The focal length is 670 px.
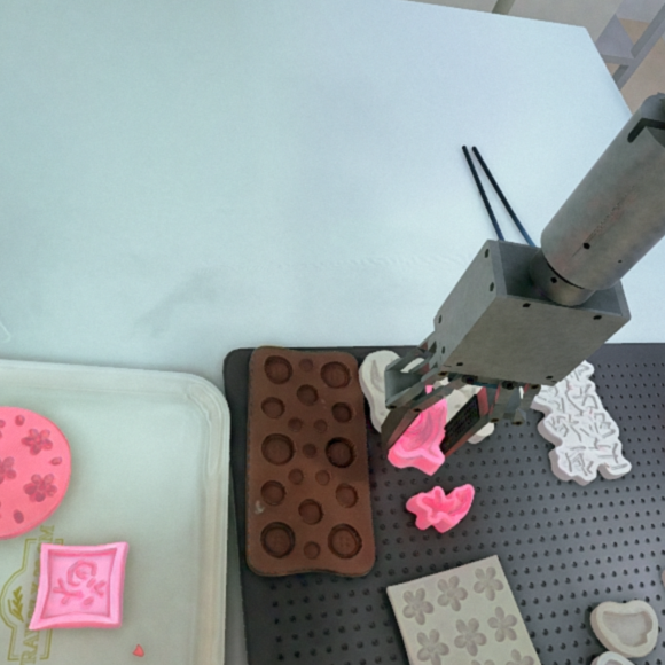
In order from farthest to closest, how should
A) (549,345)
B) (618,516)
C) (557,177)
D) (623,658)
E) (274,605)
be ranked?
(557,177) → (618,516) → (623,658) → (274,605) → (549,345)

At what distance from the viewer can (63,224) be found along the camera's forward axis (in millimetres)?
674

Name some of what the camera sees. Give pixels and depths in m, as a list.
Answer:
- pink square mould [73, 595]: 0.491 m
- brown round button mould [327, 441]: 0.614 m
- plain beige bean-shaped mould [633, 633]: 0.593 m
- white text mould [574, 415]: 0.702 m
- grey flower sheet mould [450, 636]: 0.545 m

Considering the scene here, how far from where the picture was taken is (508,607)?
1.870 feet

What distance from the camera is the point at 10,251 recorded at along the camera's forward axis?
0.642 m

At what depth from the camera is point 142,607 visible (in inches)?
19.98

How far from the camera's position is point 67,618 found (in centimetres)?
47.7

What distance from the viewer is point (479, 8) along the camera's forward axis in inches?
83.92

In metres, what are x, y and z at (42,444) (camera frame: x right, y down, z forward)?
(-0.235, 0.091, 0.543)

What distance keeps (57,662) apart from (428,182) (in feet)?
2.137

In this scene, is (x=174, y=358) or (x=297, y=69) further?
(x=297, y=69)

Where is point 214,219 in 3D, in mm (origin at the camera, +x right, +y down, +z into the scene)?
(-128, -123, 729)

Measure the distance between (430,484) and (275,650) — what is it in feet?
0.667

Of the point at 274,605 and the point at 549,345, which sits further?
the point at 274,605

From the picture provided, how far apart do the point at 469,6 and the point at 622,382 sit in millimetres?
1742

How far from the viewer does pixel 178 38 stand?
2.857 ft

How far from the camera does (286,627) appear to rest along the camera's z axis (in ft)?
1.727

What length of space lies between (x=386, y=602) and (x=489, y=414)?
195 millimetres
